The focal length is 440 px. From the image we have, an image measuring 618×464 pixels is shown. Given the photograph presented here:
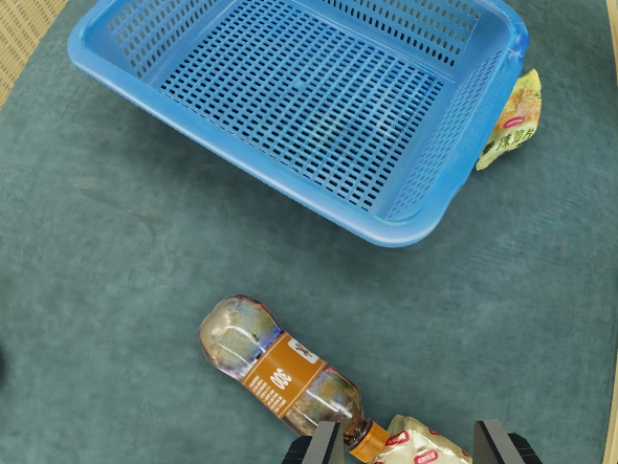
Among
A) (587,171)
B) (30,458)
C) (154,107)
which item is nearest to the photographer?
(154,107)

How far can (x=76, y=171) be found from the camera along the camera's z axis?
404mm

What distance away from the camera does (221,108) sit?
1.368ft

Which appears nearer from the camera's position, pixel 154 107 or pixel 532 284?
pixel 154 107

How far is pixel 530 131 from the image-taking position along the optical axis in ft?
1.219

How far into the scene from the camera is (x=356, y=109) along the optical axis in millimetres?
418

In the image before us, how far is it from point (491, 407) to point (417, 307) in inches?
4.47

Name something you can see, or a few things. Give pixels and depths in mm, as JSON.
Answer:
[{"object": "blue basket", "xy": [501, 56], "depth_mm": 333}, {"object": "soda bottle", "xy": [308, 392], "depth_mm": 296}]

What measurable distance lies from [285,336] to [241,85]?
9.82 inches

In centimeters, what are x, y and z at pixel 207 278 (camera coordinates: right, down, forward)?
(-8.8, 3.9, 37.6)

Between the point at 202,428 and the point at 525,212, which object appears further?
the point at 525,212

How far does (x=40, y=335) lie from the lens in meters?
0.359

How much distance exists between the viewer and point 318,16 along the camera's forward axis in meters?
0.453

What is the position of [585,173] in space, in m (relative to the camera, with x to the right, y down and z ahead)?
(0.295, -0.065, 0.409)

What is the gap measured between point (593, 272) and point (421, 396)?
0.217 m

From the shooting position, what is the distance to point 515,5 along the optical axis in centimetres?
47.8

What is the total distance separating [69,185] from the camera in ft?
1.312

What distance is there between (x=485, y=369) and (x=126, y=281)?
0.327 meters
